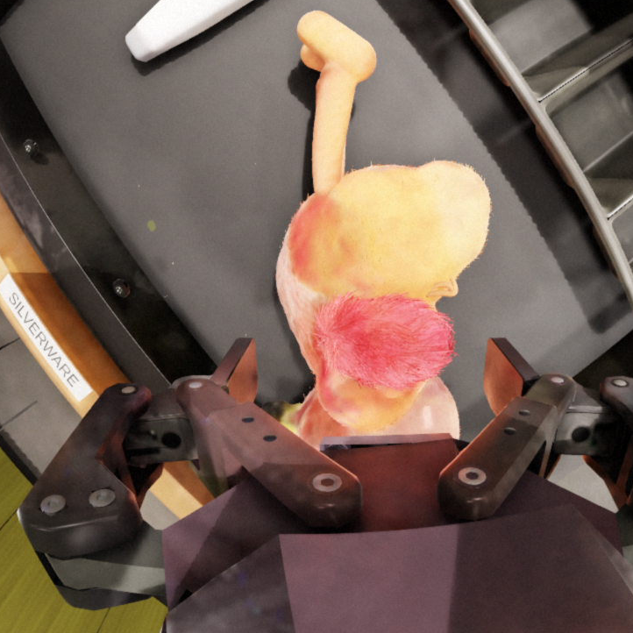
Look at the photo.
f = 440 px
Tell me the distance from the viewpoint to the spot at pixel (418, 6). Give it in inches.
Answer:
7.4 in
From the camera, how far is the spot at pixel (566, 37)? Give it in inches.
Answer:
7.2 in
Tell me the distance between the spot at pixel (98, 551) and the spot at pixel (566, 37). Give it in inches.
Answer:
11.4 in
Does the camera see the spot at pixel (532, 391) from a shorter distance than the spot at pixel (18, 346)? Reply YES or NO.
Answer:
YES
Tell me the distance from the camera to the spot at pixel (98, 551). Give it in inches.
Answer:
2.7 in
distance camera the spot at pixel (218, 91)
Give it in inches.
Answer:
8.3 in
